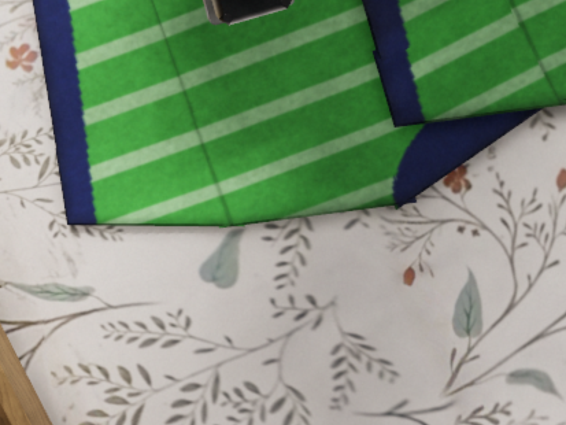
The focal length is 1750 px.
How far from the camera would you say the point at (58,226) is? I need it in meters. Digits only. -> 0.826
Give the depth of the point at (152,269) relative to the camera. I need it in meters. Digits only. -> 0.825
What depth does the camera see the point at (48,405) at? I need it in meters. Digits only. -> 0.829
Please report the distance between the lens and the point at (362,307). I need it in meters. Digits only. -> 0.822
